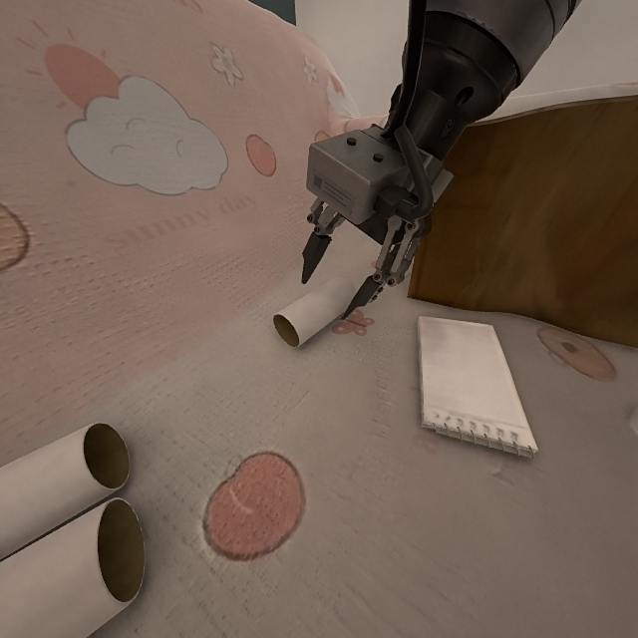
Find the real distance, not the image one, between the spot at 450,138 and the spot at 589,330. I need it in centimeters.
26
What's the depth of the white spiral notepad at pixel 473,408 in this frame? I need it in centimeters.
17
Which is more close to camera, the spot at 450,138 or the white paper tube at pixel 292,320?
spot at 450,138
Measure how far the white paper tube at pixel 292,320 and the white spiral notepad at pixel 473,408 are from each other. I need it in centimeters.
17
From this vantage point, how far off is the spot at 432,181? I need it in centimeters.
16
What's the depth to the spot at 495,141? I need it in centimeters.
20
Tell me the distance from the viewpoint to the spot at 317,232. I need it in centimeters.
22
